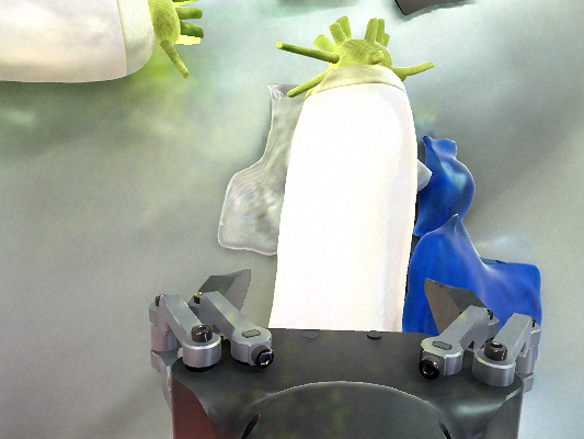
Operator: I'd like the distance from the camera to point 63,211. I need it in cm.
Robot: 24 centimeters
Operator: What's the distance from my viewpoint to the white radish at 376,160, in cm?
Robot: 21 centimeters
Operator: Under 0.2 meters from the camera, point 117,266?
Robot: No
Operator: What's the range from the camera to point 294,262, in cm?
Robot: 22 centimeters
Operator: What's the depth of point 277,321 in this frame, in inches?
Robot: 9 inches
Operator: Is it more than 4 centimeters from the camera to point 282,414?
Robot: Yes
